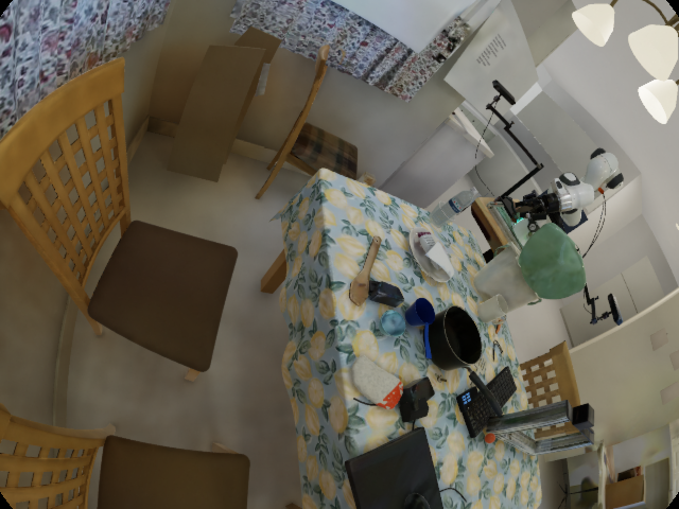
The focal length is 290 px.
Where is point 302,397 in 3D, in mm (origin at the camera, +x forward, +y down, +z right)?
(682, 375, -96)

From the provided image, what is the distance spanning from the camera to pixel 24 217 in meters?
0.274

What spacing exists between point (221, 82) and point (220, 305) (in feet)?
3.238

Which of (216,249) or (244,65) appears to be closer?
(216,249)

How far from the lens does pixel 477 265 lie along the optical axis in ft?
3.911

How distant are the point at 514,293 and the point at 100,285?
139.7cm

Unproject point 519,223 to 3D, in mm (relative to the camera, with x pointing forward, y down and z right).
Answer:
(1385, -176, 1014)

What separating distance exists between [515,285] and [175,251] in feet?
3.961

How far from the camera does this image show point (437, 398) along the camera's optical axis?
672 mm

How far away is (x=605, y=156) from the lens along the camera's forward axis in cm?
81.5

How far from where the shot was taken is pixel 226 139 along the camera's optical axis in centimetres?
133.7

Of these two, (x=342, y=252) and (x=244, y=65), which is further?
(x=244, y=65)

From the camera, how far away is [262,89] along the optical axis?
1.123 meters

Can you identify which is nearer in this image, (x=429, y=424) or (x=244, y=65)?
(x=429, y=424)

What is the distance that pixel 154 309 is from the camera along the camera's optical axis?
670mm

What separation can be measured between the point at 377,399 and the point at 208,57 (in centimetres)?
138.4

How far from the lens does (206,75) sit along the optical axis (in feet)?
3.311
